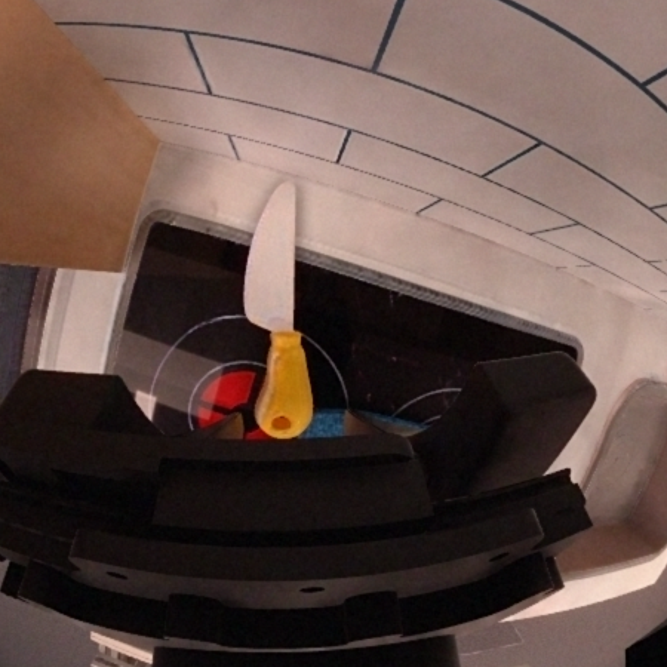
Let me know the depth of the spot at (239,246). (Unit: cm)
Its depth is about 17.9 cm.
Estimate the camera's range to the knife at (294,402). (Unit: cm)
The depth is 17.4 cm.
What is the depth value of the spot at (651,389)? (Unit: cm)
Around 22.4 cm.
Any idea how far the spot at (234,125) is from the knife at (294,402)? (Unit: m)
About 0.124 m apart.
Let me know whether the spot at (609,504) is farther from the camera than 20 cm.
Yes.
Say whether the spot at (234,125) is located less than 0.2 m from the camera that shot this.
Yes.
